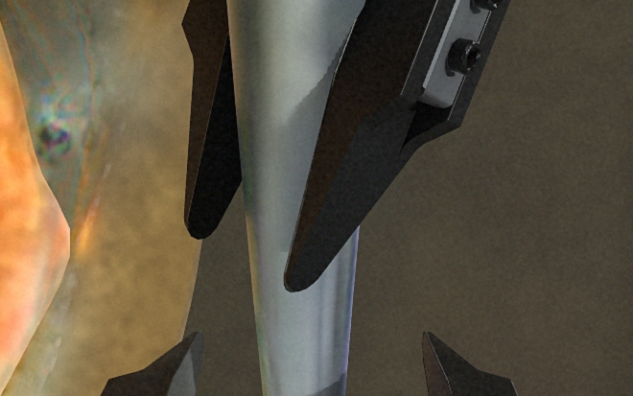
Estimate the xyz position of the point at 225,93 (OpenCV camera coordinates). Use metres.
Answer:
(-0.015, -0.018, 0.138)

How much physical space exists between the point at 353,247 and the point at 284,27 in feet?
0.153

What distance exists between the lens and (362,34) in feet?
0.387

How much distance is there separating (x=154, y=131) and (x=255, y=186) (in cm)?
36.6

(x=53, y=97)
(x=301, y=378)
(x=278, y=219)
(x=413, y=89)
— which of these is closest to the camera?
(x=413, y=89)

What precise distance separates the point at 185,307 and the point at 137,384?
1.175 feet

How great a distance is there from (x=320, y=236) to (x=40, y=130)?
38.3 cm

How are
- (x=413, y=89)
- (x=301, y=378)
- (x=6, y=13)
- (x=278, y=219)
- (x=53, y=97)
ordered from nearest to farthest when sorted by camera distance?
1. (x=413, y=89)
2. (x=278, y=219)
3. (x=301, y=378)
4. (x=6, y=13)
5. (x=53, y=97)

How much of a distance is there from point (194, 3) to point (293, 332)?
0.062 meters

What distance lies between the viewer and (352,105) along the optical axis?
11.8 centimetres

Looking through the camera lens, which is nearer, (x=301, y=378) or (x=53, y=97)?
(x=301, y=378)

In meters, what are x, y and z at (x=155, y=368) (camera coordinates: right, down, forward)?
(-0.031, 0.033, 0.156)

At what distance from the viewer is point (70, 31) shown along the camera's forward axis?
456 millimetres

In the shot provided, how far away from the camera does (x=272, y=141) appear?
0.421 feet

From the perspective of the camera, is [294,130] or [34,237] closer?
[294,130]

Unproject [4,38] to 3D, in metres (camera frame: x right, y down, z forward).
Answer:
(-0.171, -0.087, 0.445)

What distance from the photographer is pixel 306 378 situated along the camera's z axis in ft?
0.513

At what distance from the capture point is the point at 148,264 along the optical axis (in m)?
0.498

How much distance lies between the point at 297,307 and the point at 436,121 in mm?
44

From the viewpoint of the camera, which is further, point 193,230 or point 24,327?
point 24,327

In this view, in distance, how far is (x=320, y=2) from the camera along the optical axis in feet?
0.376

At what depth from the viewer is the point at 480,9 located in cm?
12.1

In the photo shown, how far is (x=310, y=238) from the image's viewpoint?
0.409 feet
